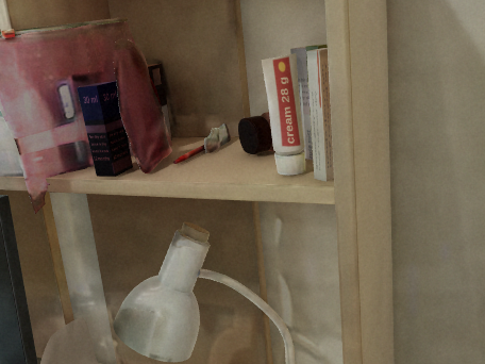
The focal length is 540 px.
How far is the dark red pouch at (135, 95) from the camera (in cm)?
64.0
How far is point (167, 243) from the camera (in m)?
0.893
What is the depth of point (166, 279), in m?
0.717
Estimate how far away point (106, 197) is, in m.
0.923
